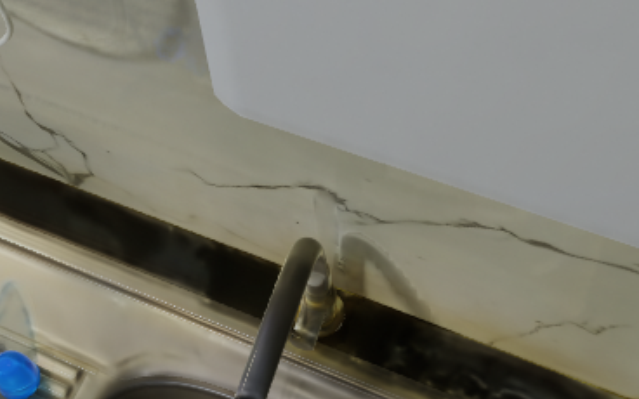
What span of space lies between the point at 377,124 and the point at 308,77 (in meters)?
0.04

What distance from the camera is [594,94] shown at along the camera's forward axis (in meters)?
0.39

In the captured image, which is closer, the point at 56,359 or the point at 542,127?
the point at 542,127

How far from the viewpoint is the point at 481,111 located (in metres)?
0.43

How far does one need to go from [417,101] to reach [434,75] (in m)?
0.02

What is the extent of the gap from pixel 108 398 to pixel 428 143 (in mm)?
692

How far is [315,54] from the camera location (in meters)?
0.44

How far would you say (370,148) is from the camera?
492 mm

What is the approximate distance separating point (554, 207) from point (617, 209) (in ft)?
0.10

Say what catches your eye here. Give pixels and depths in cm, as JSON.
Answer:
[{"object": "blue translucent dome cap", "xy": [11, 382], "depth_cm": 100.9}, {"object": "metal tap", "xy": [299, 290], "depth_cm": 84.4}]

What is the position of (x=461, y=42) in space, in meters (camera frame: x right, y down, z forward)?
(0.057, -0.064, 0.393)

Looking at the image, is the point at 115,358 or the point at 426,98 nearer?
the point at 426,98

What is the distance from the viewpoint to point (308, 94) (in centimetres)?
47.1

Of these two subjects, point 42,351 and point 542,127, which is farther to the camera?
point 42,351

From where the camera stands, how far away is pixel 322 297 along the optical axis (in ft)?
3.29

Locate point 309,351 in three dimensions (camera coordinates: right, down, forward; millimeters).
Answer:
(-11, 167, 1059)

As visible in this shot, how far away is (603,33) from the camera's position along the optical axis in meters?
0.36

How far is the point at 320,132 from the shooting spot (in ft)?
1.64
